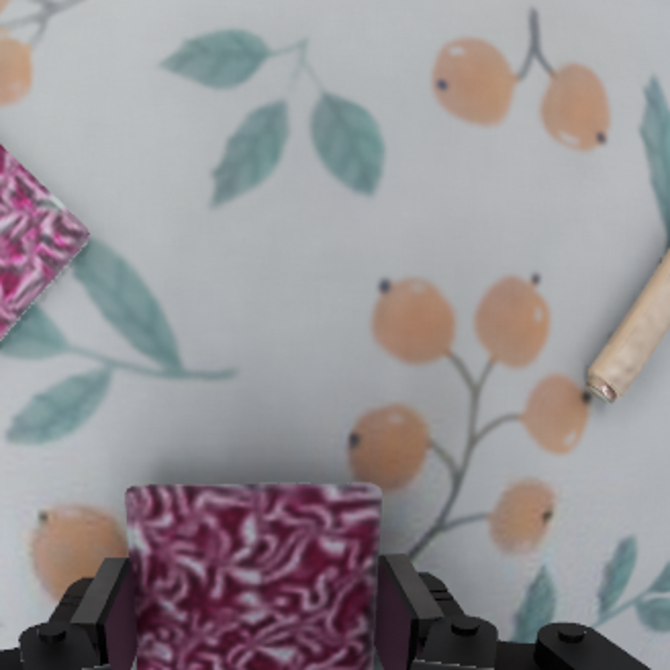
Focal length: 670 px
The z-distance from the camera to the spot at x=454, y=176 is 16.3 centimeters.
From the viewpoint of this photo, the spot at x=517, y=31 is 16.3 centimeters away.
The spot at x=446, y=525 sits 16.7 centimeters from the camera.
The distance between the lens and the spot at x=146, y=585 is 13.6 centimeters.
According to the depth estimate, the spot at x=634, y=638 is 17.8 centimeters from the camera.
